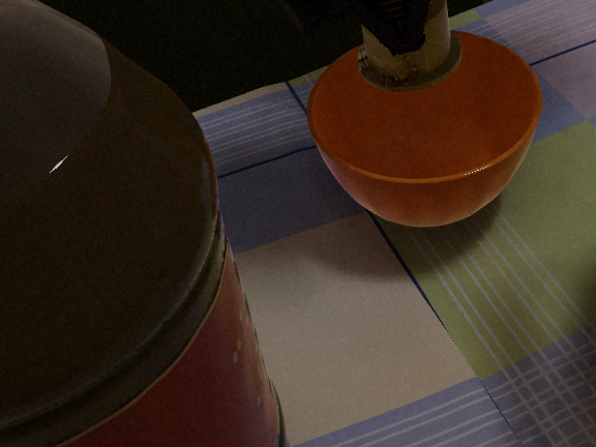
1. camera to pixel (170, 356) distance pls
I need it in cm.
26.4
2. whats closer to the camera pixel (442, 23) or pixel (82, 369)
pixel (82, 369)
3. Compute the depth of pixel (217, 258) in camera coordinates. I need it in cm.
28.3
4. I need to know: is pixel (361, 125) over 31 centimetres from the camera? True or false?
true
